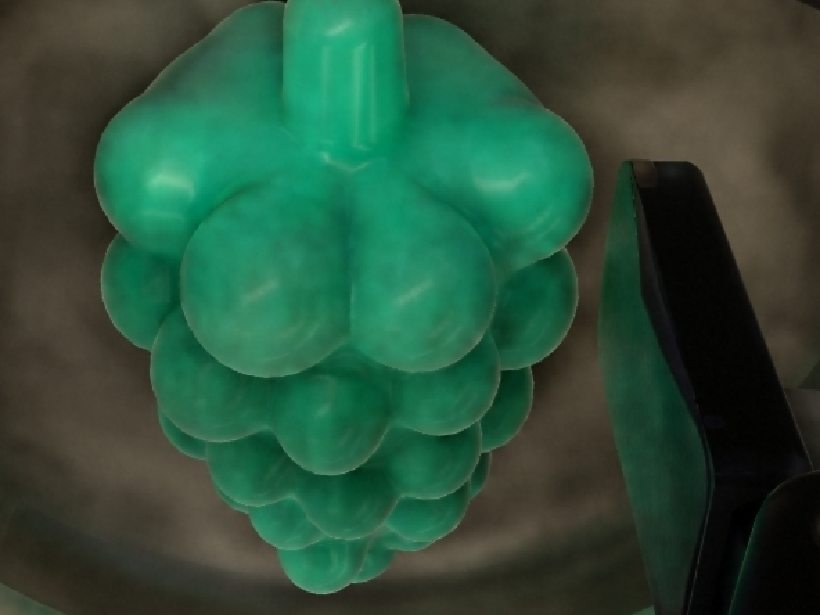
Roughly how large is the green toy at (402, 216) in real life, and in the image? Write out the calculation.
Physical size ≈ 4.4 cm
Endpoints: (162, 427), (537, 99)
Size in the image = √((537 − 162)² + (427 − 99)²) = 498 px
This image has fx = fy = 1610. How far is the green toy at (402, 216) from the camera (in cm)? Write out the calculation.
Depth = focal length × physical size / size in the image = 1610 × 4.4 / 498 = 14.2 cm
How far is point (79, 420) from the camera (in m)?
0.190
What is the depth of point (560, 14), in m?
0.160
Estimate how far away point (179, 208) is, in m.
0.138
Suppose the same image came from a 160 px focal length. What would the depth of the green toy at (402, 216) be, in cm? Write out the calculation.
Depth = focal length × physical size / size in the image = 160 × 4.4 / 498 = 1.4 cm
